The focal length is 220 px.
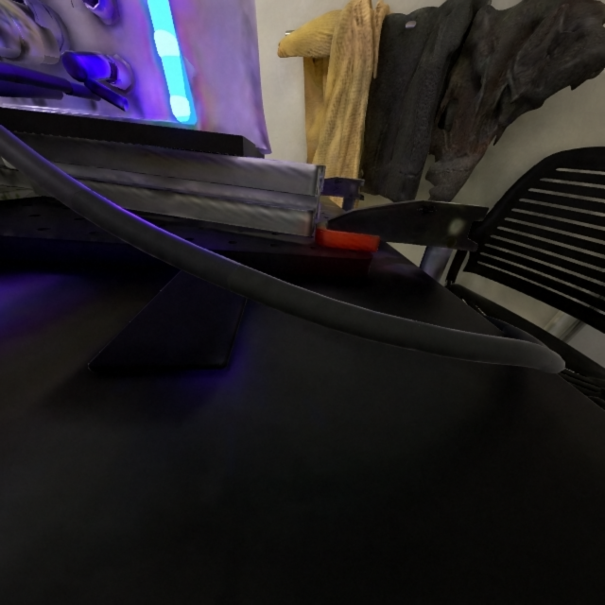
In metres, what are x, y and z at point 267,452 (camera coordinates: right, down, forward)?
(-0.008, 0.035, 0.051)

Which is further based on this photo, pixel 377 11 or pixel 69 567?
pixel 377 11

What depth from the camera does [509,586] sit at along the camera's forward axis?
0.122 feet

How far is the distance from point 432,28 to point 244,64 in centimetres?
69.2

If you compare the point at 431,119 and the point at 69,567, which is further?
the point at 431,119

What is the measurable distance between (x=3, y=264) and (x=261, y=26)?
1121mm

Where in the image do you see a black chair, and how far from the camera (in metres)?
(561, 158), 0.526 metres

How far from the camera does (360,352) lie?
8.1 cm

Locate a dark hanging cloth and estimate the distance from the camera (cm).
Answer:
(510,77), 47.2 cm

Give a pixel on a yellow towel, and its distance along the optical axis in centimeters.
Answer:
(340,112), 63.2 centimeters

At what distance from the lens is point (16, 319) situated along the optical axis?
0.258 ft

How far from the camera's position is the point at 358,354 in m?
0.081

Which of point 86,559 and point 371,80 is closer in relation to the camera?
point 86,559

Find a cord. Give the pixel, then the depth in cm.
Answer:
[475,343], 4.0 cm

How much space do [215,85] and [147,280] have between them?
14.6 cm

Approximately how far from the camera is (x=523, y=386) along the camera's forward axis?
0.075m

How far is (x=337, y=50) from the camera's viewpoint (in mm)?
585

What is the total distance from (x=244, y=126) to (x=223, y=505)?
0.224 m

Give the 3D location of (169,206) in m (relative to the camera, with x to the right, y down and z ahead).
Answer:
(-0.090, -0.065, 0.148)

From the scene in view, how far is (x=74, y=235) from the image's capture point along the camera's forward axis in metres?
0.117

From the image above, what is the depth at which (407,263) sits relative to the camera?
0.555ft
